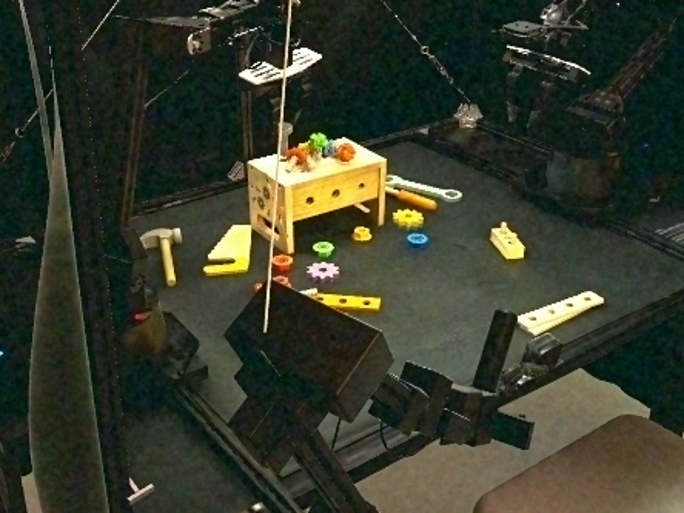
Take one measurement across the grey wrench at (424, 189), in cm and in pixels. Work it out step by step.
Actual span ≈ 15.0 cm
Edges: (389, 181), (462, 198)
Span in the image = √((462 − 389)² + (198 − 181)²) = 75 px
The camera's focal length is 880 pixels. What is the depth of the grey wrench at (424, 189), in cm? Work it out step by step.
Depth = focal length × actual span ÷ span in the image = 880 × 15.0 ÷ 75 = 176.0 cm
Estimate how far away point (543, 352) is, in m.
1.143
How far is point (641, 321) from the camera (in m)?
1.288
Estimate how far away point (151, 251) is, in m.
1.495
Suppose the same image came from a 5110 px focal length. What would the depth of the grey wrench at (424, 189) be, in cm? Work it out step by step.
Depth = focal length × actual span ÷ span in the image = 5110 × 15.0 ÷ 75 = 1022.0 cm
